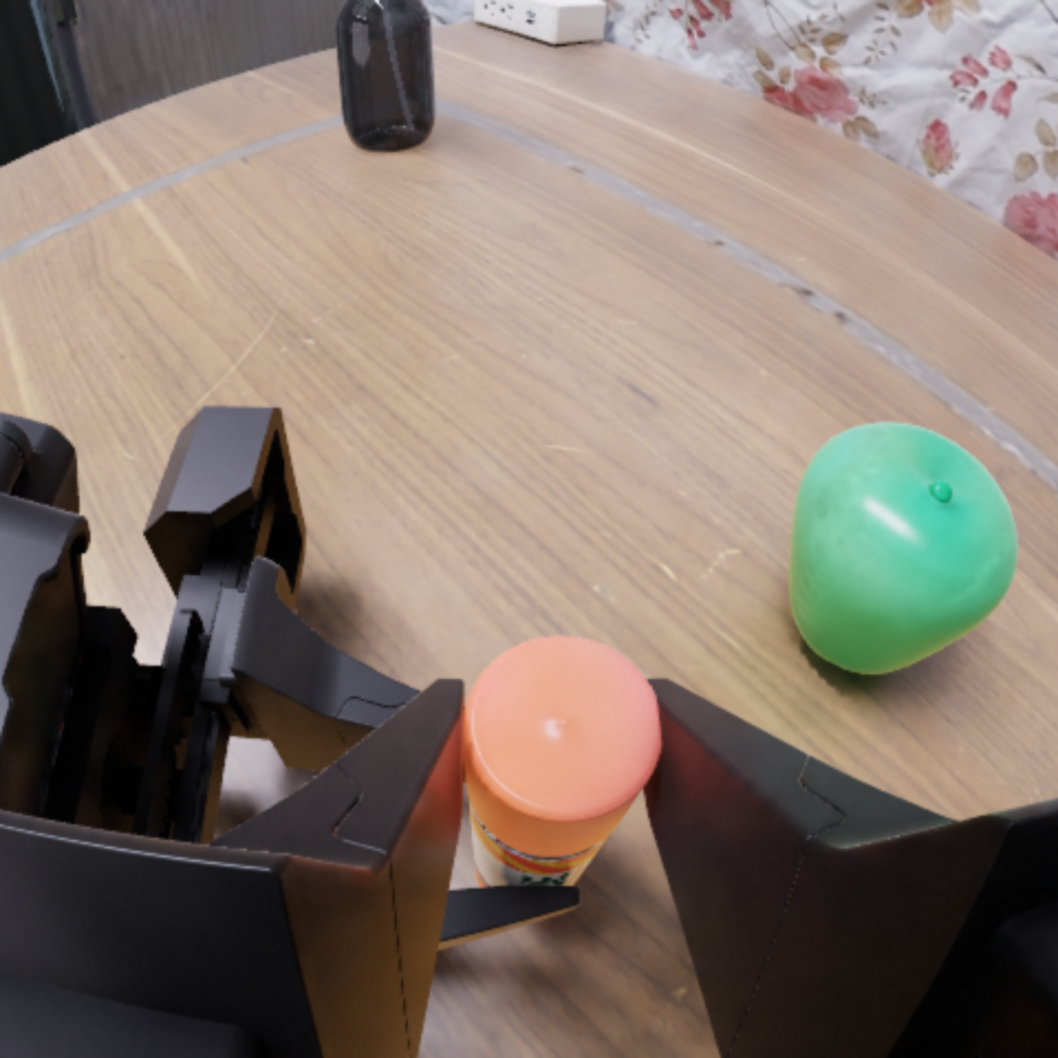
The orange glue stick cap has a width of 0.026 m.
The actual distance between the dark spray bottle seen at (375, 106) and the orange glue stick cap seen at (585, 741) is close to 0.439 m.
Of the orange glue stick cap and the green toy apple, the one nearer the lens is the orange glue stick cap.
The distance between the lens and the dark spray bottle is 0.403 m.
